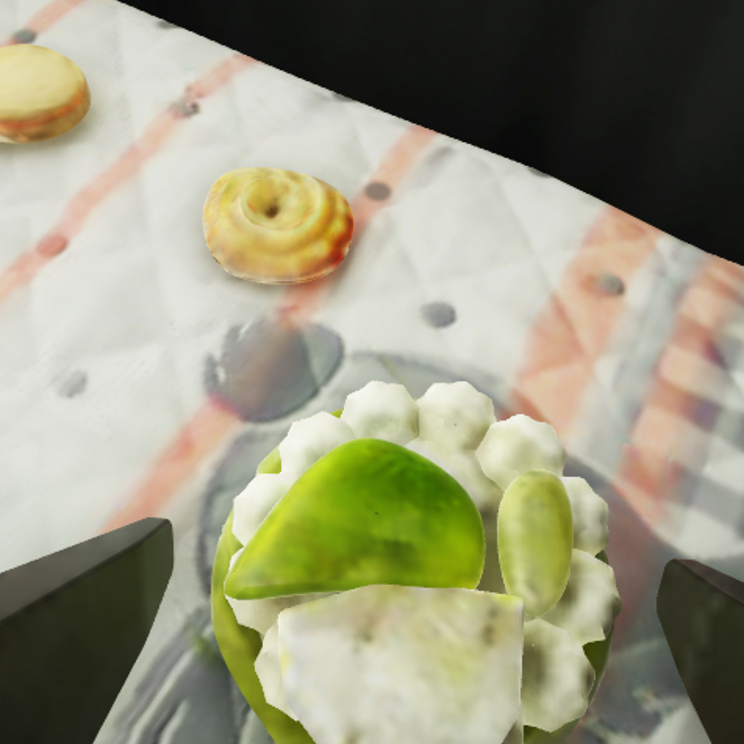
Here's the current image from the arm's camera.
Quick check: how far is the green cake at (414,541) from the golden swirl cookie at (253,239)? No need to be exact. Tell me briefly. It comes to 11 centimetres.
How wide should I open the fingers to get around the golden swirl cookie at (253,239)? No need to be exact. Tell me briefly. That'd be about 4 centimetres.
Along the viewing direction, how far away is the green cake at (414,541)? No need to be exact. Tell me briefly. 8 centimetres or so.
